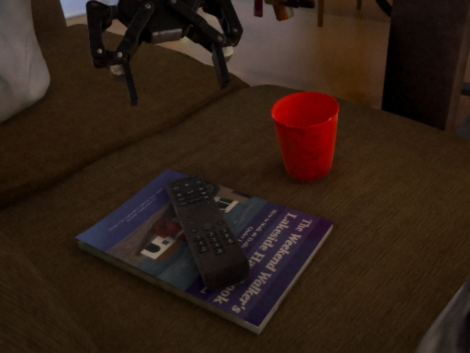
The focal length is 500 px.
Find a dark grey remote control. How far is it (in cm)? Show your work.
Pixel: (215, 244)
Edge pixels: (186, 239), (227, 222)
Apparent size = √((227 − 186)² + (239 − 222)²) = 44 px
True size ≈ 4.4 cm
Depth = focal length × true size / apparent size = 500 × 4.4 / 44 = 50.0 cm
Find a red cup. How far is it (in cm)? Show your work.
Pixel: (303, 138)
Edge pixels: (304, 91), (304, 181)
Apparent size = 181 − 91 = 90 px
True size ≈ 10.5 cm
Depth = focal length × true size / apparent size = 500 × 10.5 / 90 = 58.3 cm
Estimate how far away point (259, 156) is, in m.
0.650
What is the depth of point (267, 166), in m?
0.628
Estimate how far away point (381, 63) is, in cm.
226.8
